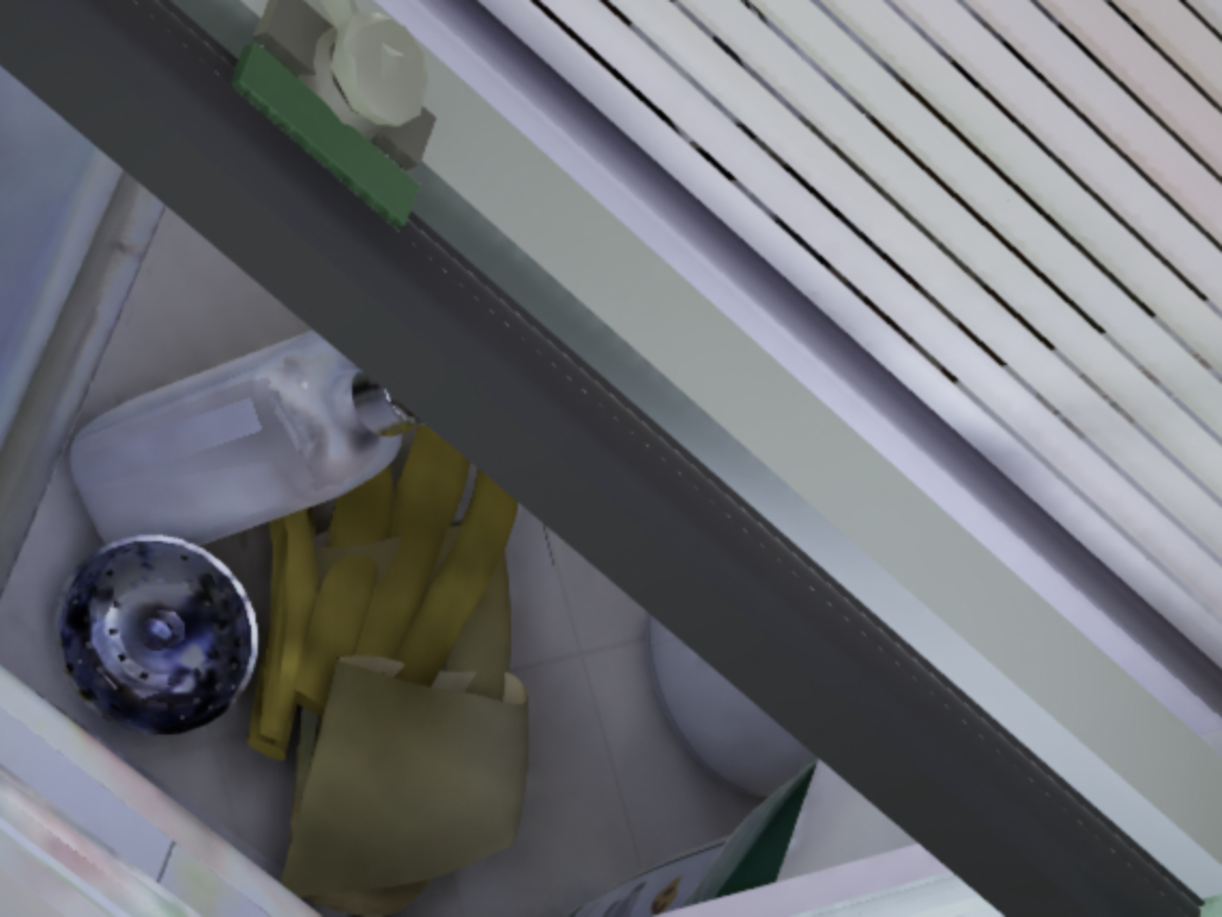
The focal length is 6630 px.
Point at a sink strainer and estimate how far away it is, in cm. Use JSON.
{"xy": [159, 600], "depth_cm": 266.3}
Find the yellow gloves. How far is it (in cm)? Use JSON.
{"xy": [432, 804], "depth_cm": 270.8}
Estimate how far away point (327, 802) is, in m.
2.68
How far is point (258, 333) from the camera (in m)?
2.77
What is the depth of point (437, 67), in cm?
184.1
